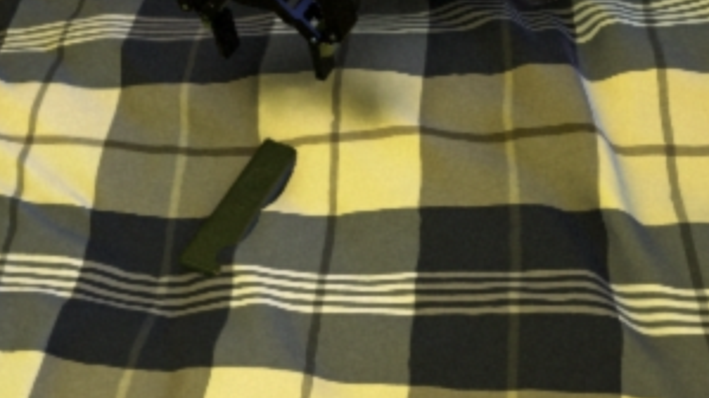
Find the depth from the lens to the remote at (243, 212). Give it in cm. About 81.9 cm.
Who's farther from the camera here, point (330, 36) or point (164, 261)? Point (164, 261).
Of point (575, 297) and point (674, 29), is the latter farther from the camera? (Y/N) Y.
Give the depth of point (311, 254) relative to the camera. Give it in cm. About 78.8 cm.
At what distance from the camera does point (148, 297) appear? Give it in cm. About 80.2 cm.
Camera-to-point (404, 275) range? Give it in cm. About 75.3 cm.
